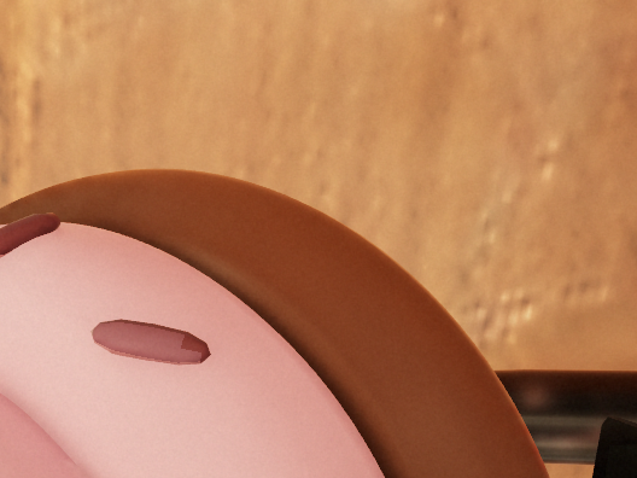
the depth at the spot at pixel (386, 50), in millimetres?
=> ~166mm
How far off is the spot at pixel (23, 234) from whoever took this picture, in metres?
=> ~0.07m
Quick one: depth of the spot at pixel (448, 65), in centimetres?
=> ~17cm
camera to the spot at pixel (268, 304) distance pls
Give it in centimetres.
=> ~7cm
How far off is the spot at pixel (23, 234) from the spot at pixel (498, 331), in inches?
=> ~5in
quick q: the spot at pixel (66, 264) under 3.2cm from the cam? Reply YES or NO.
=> NO
